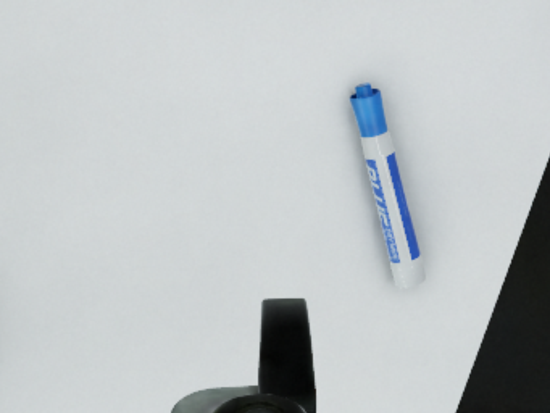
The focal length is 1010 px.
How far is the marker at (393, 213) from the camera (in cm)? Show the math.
Real size ≈ 9.2 cm
Edges: (375, 137), (412, 287)
Apparent size = √((412 - 375)² + (287 - 137)²) = 154 px
Depth = focal length × real size / apparent size = 1010 × 9.2 / 154 = 60.3 cm
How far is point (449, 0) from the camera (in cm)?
55.8
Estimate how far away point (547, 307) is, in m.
1.318
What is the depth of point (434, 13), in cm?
55.9
